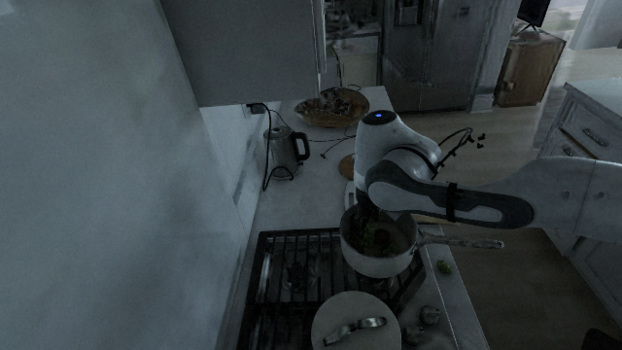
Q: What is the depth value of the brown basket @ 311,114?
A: 145.6cm
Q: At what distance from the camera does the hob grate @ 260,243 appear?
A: 92.2cm
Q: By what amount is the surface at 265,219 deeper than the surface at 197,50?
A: 45.6cm
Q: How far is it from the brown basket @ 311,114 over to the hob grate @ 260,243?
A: 75.3cm
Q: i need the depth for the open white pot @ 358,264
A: 76.0cm
